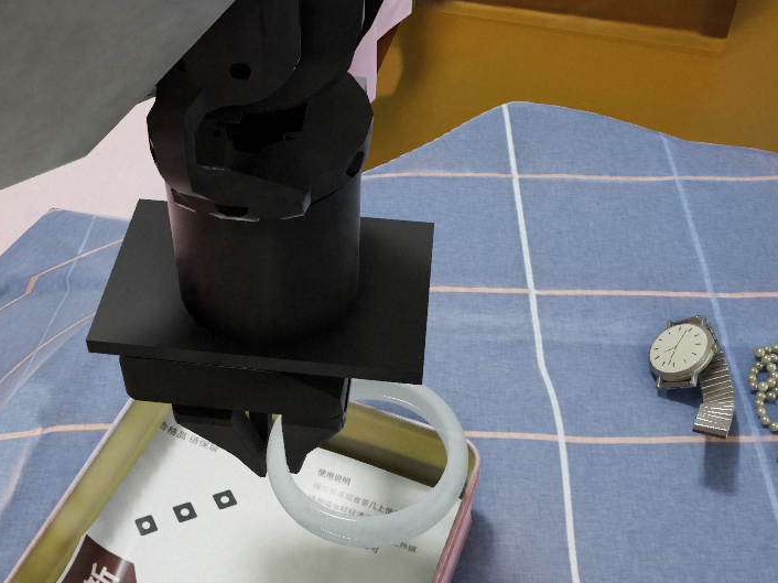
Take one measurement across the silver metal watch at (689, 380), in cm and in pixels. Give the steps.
Physical size ≈ 3.0 cm
Opposite edges: (667, 388), (728, 369)
Apparent size = √((728 − 667)² + (388 − 369)²) = 64 px
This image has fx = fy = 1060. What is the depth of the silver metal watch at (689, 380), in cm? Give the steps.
Depth = focal length × physical size ÷ apparent size = 1060 × 3.0 ÷ 64 = 49.7 cm
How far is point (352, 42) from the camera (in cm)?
23.8
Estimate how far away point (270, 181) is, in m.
0.27
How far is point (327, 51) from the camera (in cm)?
24.0
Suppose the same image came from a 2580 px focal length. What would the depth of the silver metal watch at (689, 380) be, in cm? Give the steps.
Depth = focal length × physical size ÷ apparent size = 2580 × 3.0 ÷ 64 = 120.9 cm
